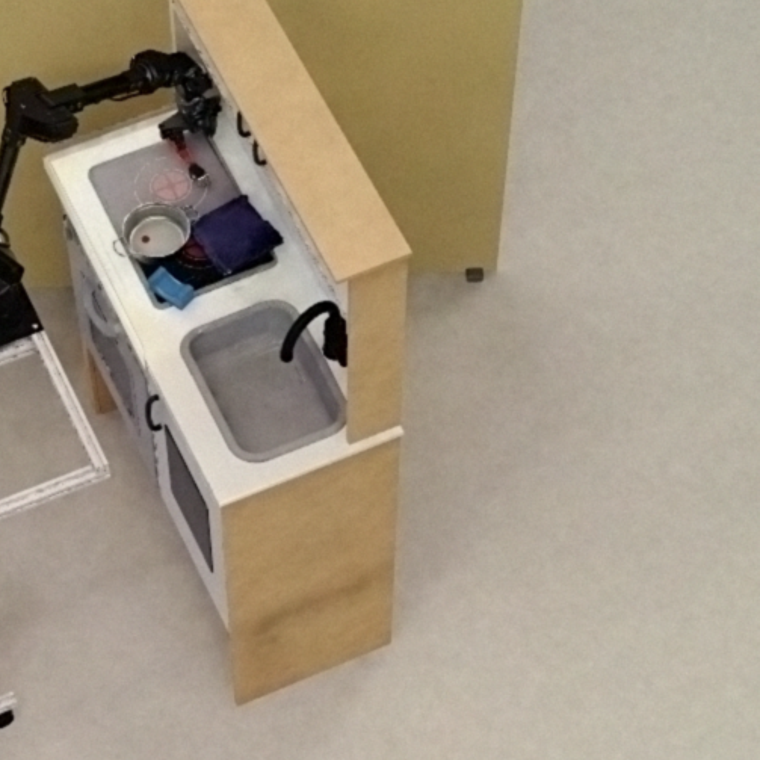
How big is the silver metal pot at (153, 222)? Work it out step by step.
Physical span ≈ 10.1 cm
Edge pixels: (125, 216), (187, 245)
Span in pixels = √((187 − 125)² + (245 − 216)²) = 68 px
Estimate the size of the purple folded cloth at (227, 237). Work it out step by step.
Physical span ≈ 10.4 cm
Edge pixels: (203, 252), (262, 217)
Span in pixels = √((262 − 203)² + (252 − 217)²) = 69 px
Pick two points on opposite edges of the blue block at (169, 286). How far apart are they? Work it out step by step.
Physical span ≈ 6.9 cm
Edge pixels: (151, 275), (191, 301)
Span in pixels = √((191 − 151)² + (301 − 275)²) = 48 px
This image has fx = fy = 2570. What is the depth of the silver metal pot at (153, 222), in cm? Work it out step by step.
Depth = focal length × physical span / span in pixels = 2570 × 10.1 / 68 = 381.7 cm
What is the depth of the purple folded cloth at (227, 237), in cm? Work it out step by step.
Depth = focal length × physical span / span in pixels = 2570 × 10.4 / 69 = 387.4 cm
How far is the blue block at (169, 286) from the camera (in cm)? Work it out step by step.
Depth = focal length × physical span / span in pixels = 2570 × 6.9 / 48 = 369.4 cm
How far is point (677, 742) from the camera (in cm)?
408.3
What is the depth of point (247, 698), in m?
4.119
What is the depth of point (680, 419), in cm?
439.3
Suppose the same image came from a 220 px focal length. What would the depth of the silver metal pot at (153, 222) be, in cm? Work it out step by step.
Depth = focal length × physical span / span in pixels = 220 × 10.1 / 68 = 32.7 cm
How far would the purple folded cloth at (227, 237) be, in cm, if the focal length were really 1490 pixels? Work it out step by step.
Depth = focal length × physical span / span in pixels = 1490 × 10.4 / 69 = 224.6 cm
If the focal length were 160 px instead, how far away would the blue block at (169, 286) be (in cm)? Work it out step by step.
Depth = focal length × physical span / span in pixels = 160 × 6.9 / 48 = 23.0 cm
